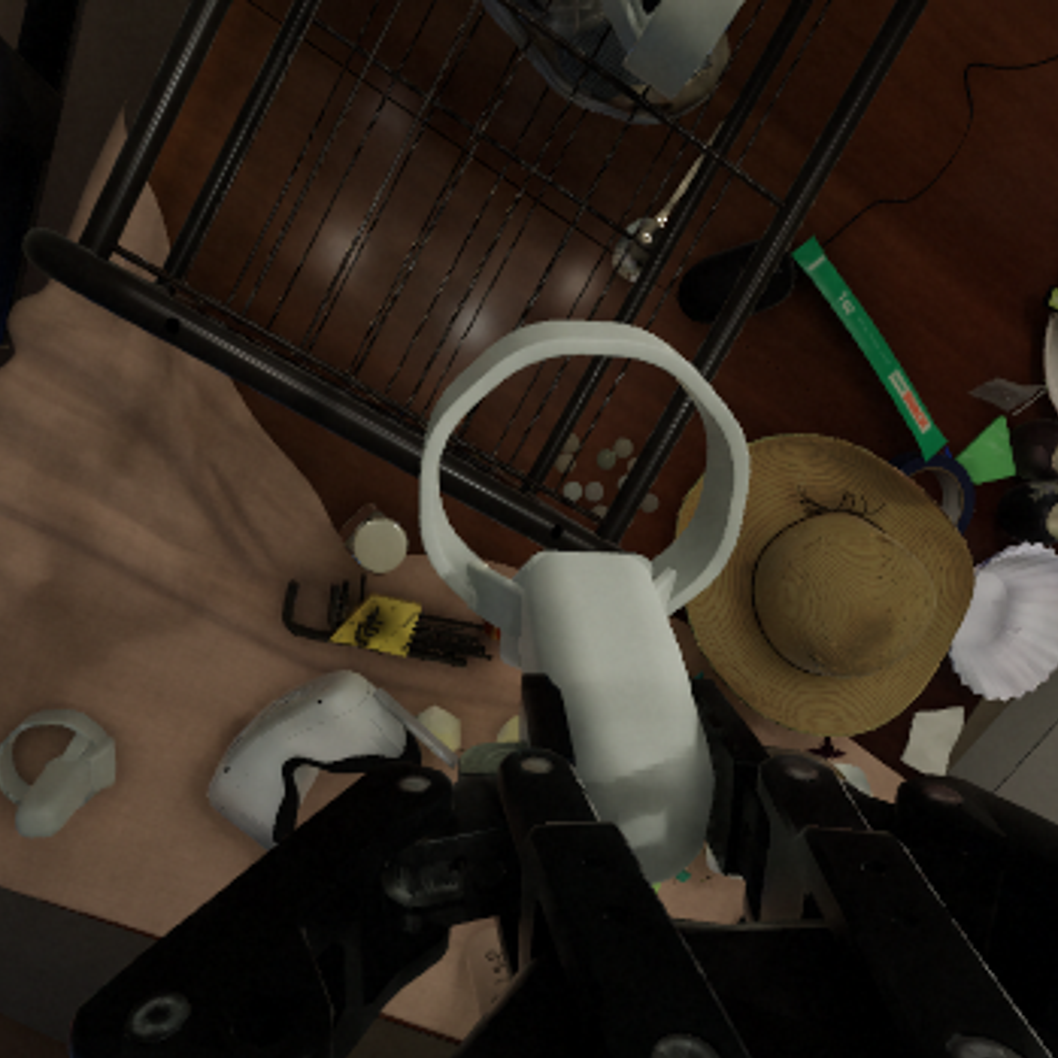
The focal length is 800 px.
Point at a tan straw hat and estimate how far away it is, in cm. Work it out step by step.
Pixel: (795, 589)
Endpoints: (782, 726), (882, 461)
Apparent size = √((882 − 782)² + (726 − 461)²) = 283 px
Physical size ≈ 26.9 cm
Distance from the camera = focal length × physical size / apparent size = 800 × 26.9 / 283 = 76.0 cm
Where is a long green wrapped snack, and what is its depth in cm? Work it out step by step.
Pixel: (877, 356)
Endpoints: (803, 244), (939, 451)
Apparent size = √((939 − 803)² + (451 − 244)²) = 248 px
Physical size ≈ 23.6 cm
Distance from the camera = focal length × physical size / apparent size = 800 × 23.6 / 248 = 76.1 cm
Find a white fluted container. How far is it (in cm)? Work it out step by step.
Pixel: (1032, 613)
Endpoints: (992, 699), (1041, 543)
Apparent size = √((1041 − 992)² + (699 − 543)²) = 164 px
Physical size ≈ 17.0 cm
Distance from the camera = focal length × physical size / apparent size = 800 × 17.0 / 164 = 82.9 cm
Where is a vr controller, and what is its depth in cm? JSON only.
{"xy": [659, 783], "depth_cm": 13.4}
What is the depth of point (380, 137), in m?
0.660
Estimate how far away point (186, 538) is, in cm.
69.6
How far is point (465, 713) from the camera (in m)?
0.788
